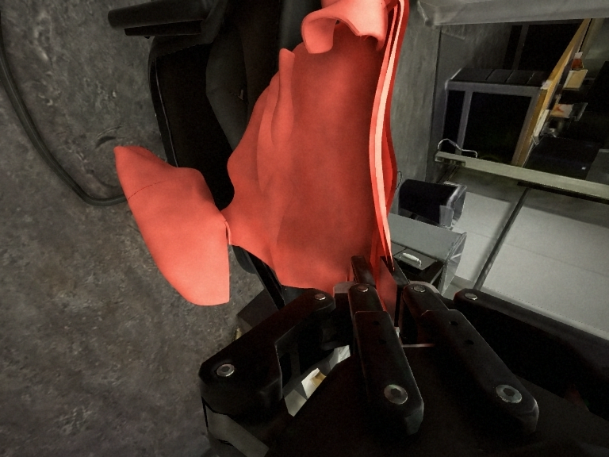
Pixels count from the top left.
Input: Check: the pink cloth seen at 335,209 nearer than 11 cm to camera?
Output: No
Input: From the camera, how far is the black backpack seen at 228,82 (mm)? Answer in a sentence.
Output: In this image, the depth of the black backpack seen at 228,82 is roughly 419 mm.
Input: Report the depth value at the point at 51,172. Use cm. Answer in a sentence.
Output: From where the picture was taken, the point at 51,172 is about 85 cm away.
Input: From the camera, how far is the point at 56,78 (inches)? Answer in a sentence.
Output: From the lens, the point at 56,78 is about 31 in away.
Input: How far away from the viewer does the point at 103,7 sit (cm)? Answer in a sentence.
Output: The distance from the camera to the point at 103,7 is 82 cm.
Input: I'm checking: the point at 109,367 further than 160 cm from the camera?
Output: No
